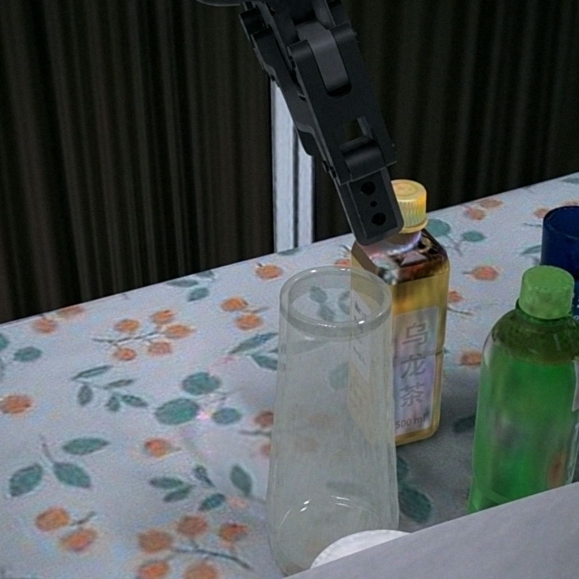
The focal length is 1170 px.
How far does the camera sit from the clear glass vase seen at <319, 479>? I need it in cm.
69.0
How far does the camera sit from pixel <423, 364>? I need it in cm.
81.6
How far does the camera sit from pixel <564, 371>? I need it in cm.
65.4
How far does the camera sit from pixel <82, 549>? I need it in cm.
76.9
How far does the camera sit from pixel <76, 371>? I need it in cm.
93.3
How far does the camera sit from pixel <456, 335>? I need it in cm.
97.1
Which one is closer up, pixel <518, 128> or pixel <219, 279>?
pixel <219, 279>
